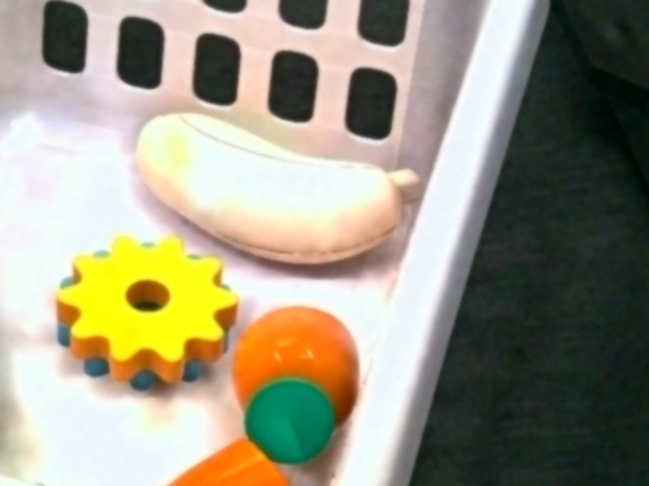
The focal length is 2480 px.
Prompt: Give me the depth of the spot at 113,325.
Response: Depth: 72.6 cm.

Prompt: Give me the depth of the toy banana at pixel 317,201.
Response: Depth: 75.5 cm.

Prompt: Give me the depth of the spot at 31,117.
Response: Depth: 81.4 cm.

Prompt: Give me the depth of the spot at 500,217.
Response: Depth: 81.0 cm.

